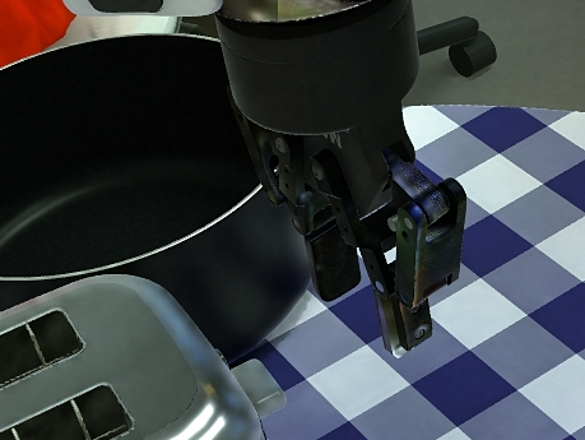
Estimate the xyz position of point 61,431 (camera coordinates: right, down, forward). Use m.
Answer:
(-0.092, 0.085, 0.646)

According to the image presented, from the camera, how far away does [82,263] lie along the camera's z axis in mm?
1012

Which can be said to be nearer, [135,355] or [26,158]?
[135,355]

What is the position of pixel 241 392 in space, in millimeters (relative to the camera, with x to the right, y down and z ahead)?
(-20, 68, 639)

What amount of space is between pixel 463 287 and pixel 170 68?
0.239 meters

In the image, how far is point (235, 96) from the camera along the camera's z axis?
0.622 metres

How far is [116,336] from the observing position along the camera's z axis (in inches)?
26.04

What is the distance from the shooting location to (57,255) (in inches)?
40.27

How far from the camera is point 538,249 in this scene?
3.114ft

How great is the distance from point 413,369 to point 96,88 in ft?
0.969

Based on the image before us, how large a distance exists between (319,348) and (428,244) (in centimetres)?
31.1

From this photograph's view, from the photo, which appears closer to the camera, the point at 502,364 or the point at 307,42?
the point at 307,42

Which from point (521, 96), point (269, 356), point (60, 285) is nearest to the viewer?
point (60, 285)

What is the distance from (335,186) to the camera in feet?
2.073

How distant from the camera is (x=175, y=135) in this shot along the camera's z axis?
1.056 metres

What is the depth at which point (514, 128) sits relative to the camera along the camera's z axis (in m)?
1.048

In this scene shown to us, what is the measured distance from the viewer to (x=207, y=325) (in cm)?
87.5

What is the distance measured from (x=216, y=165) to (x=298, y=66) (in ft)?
1.549

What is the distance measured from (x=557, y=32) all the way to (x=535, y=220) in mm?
1683

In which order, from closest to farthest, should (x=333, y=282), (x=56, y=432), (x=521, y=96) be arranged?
(x=56, y=432) < (x=333, y=282) < (x=521, y=96)

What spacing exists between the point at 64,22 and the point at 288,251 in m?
0.752

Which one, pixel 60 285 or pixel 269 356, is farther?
pixel 269 356

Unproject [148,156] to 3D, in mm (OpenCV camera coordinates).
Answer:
(-95, -42, 1068)
